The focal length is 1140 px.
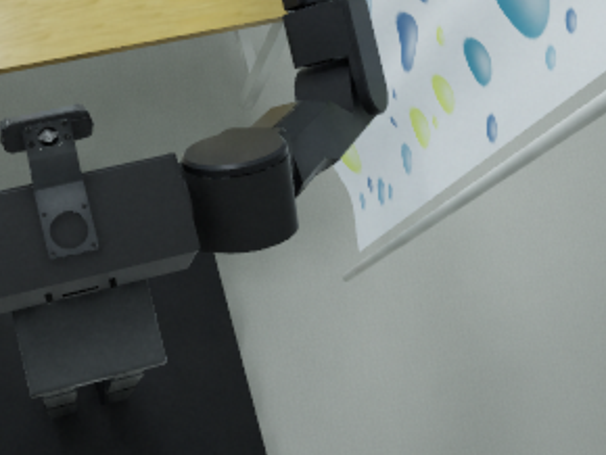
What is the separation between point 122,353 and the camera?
128.5 centimetres

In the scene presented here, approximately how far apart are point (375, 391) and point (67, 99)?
927mm

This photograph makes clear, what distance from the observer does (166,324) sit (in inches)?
85.82

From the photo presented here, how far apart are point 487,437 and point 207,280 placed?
74.9 cm

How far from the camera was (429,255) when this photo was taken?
257.0 centimetres

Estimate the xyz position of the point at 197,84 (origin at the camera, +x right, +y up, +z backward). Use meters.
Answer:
(-0.238, 0.322, -2.545)

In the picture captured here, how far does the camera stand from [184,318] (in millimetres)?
2189

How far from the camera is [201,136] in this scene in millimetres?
2522

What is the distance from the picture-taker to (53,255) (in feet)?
3.841

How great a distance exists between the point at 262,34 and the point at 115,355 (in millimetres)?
1446

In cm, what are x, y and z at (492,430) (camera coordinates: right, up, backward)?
(41.2, -44.5, -251.8)

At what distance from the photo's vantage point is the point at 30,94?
2.466 metres

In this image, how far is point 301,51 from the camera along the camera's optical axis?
156.4 centimetres

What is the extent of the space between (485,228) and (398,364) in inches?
14.85

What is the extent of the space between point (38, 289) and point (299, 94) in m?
0.544

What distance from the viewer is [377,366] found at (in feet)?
8.190

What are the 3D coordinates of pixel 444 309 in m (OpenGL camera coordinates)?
(0.313, -0.183, -2.552)
